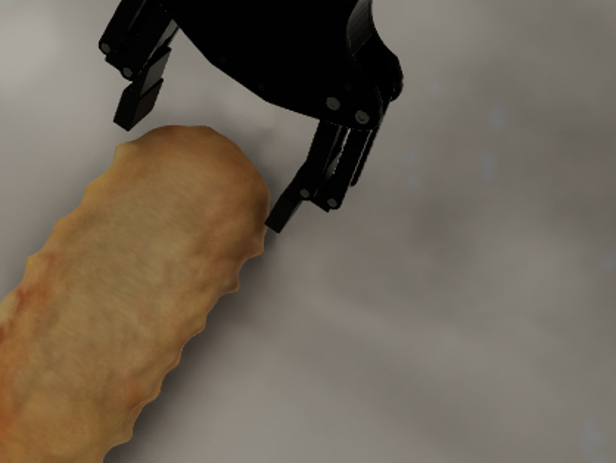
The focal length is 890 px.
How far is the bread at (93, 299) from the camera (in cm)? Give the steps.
True span ≈ 6.5 cm
Edges: (31, 255), (179, 361)
Span in pixels = √((179 − 31)² + (361 − 255)²) = 182 px
Depth = focal length × true span ÷ span in pixels = 890 × 6.5 ÷ 182 = 31.8 cm
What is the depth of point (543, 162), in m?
0.391
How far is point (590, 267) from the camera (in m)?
0.389
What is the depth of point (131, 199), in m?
0.327
